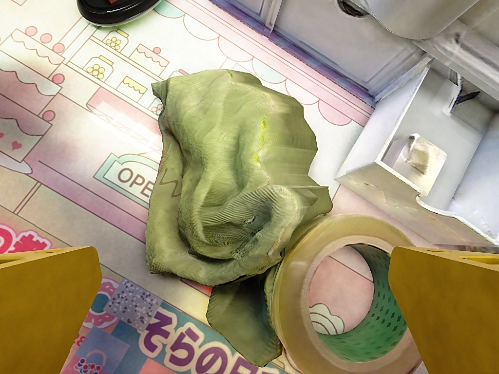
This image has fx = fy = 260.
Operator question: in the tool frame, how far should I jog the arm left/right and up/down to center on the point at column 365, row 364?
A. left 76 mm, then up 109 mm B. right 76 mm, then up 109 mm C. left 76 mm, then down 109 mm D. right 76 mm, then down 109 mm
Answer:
D.
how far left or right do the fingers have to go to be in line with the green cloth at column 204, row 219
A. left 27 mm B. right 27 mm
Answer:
A.
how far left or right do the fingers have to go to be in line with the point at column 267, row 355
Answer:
right 15 mm
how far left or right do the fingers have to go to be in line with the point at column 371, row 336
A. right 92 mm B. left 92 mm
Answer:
A.
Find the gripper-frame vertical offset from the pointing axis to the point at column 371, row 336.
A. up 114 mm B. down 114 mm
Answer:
B.
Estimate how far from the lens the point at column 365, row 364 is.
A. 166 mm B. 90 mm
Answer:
A.
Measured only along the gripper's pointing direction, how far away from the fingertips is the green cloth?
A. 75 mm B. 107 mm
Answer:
A.
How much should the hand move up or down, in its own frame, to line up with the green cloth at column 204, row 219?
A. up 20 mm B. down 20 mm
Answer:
B.
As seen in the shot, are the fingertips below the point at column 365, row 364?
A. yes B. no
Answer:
B.
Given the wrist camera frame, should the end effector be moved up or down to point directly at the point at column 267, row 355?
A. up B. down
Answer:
B.
